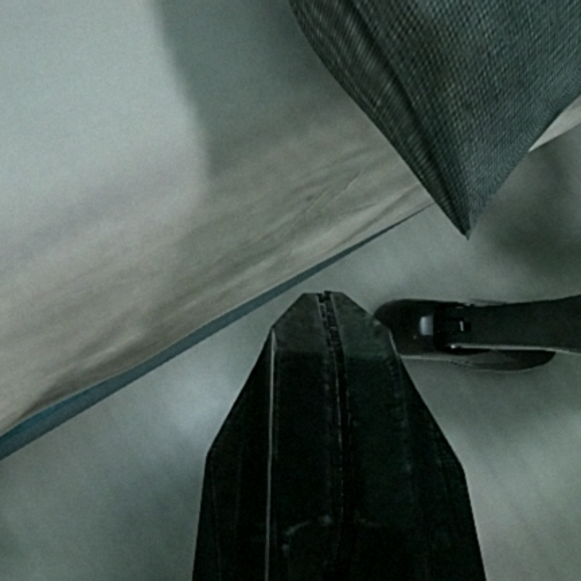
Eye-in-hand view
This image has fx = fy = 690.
1. Am I to the right of point <18, 409>, meaning I should slide left?
yes
2. How far in front of the end effector tip, along its axis, is point <18, 409>? (Unit: inches) Use a full sentence.
Along where the gripper points, the separation between its tips and point <18, 409> is 4.4 inches.
3. Check the distance from my fingertips to point <336, 153>. (Unit: inches) Use a full sentence.
Point <336, 153> lies roughly 6.6 inches from the fingertips.
